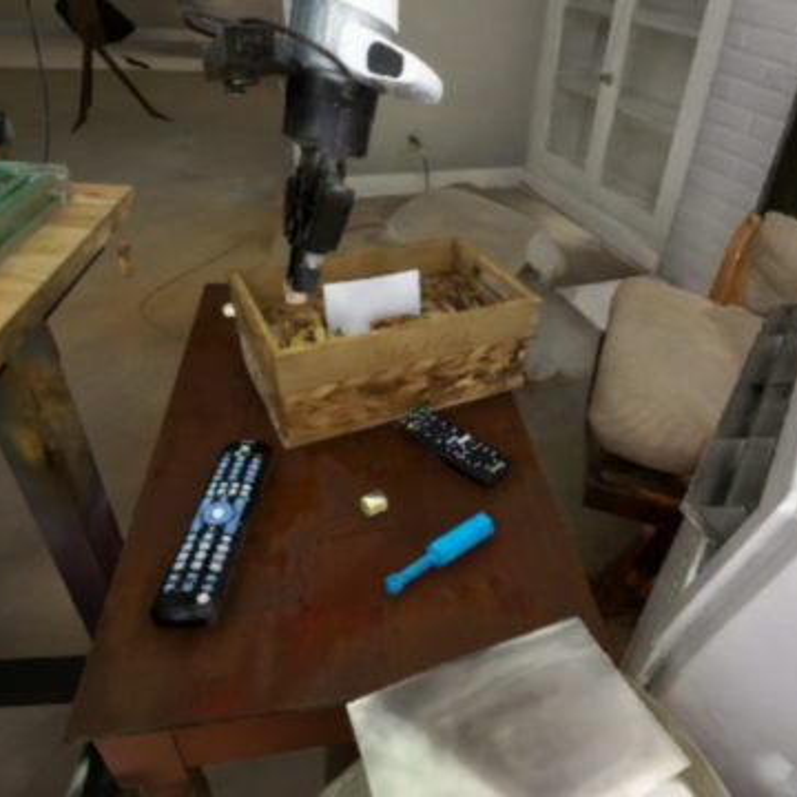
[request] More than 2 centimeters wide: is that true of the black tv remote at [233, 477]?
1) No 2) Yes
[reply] 2
